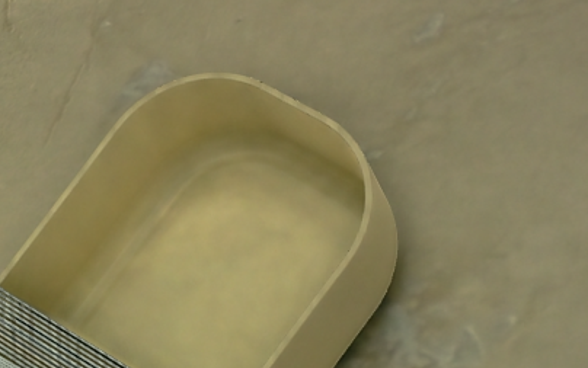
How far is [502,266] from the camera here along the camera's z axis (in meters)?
0.545

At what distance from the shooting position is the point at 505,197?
1.826 ft

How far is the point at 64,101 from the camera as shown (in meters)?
0.630

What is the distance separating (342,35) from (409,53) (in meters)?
0.027

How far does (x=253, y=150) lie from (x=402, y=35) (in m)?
0.067

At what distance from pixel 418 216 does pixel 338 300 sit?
0.195 feet

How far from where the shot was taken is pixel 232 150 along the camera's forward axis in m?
0.591

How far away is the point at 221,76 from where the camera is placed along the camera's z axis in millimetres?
556

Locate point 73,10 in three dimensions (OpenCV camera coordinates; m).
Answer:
(-0.085, -0.067, 0.648)

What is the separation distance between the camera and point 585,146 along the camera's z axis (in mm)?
557

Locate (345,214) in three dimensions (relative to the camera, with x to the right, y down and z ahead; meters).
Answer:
(0.017, 0.010, 0.567)

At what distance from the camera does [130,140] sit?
0.567 m

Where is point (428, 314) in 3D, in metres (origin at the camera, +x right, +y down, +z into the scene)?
(0.043, 0.042, 0.545)

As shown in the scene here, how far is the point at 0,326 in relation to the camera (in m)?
0.524

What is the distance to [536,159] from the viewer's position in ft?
1.836
